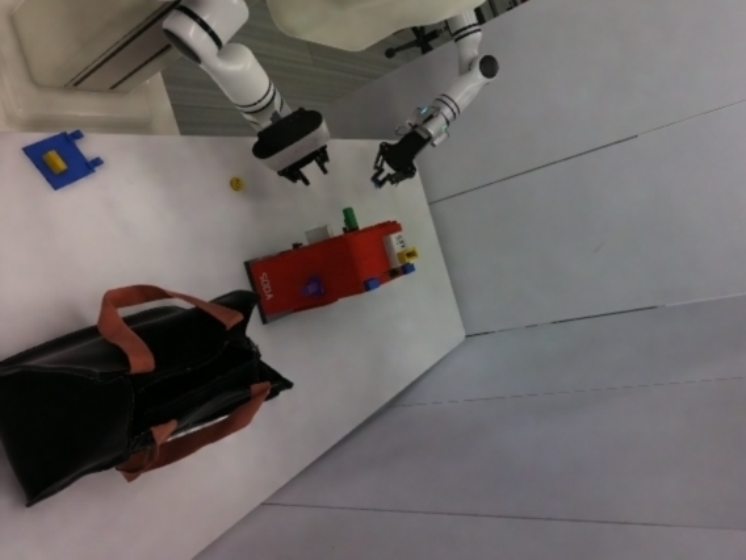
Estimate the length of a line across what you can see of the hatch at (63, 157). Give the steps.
Physical size: about 6.2 cm
Edges: (52, 136), (75, 181)
Apparent size = sqrt((75 - 52)^2 + (181 - 136)^2) = 51 px
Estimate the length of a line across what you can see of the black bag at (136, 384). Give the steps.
Physical size: about 20.4 cm
Edges: (102, 297), (168, 464)
Apparent size = sqrt((168 - 102)^2 + (464 - 297)^2) = 180 px
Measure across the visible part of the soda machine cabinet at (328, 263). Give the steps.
Physical size: about 8.6 cm
Edges: (322, 244), (339, 298)
Apparent size = sqrt((339 - 322)^2 + (298 - 244)^2) = 57 px
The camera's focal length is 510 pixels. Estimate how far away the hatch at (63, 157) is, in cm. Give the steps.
Depth = focal length * physical size / apparent size = 510 * 6.2 / 51 = 62.0 cm
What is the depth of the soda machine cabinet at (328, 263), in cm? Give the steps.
Depth = focal length * physical size / apparent size = 510 * 8.6 / 57 = 76.9 cm
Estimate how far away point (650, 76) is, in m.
1.14
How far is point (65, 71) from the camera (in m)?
0.98
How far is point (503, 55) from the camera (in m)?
1.30
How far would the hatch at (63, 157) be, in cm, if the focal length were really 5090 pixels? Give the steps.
Depth = focal length * physical size / apparent size = 5090 * 6.2 / 51 = 618.8 cm
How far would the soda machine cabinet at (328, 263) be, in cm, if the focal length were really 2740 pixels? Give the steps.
Depth = focal length * physical size / apparent size = 2740 * 8.6 / 57 = 413.4 cm
